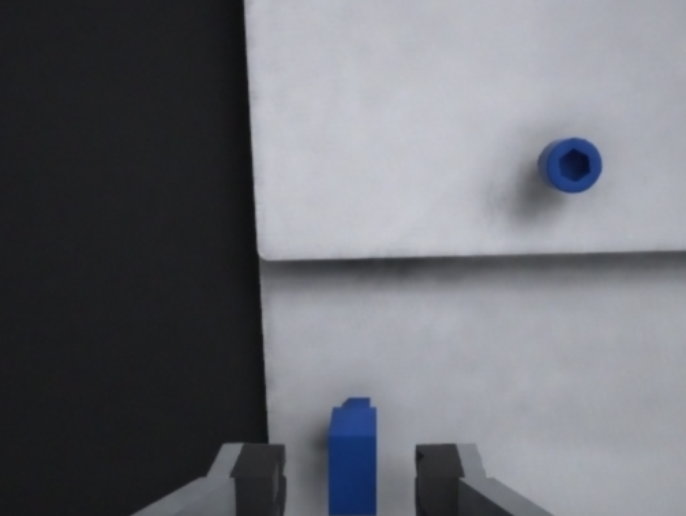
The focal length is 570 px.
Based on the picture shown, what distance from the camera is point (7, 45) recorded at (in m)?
0.160

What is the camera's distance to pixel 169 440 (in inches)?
7.04

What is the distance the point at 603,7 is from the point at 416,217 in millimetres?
67

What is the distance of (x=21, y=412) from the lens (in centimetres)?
18.0

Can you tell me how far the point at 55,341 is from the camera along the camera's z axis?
6.89 inches

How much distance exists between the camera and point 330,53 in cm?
13.6

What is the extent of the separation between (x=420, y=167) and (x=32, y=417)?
13.8cm

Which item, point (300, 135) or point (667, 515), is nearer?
point (300, 135)

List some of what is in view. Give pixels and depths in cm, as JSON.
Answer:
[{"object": "small blue cylinder", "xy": [558, 171], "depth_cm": 12.4}]

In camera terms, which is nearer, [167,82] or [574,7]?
[574,7]

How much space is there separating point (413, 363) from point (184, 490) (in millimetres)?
70

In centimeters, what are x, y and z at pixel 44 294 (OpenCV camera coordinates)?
(-8.7, 1.0, 17.2)

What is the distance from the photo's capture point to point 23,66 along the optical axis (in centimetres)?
16.1

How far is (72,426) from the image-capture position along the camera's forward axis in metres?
0.180

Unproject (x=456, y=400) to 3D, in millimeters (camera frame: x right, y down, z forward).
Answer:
(33, 41, 165)

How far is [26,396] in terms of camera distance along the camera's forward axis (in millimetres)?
179

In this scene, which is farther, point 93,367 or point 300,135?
point 93,367

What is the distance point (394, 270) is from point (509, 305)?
0.110ft
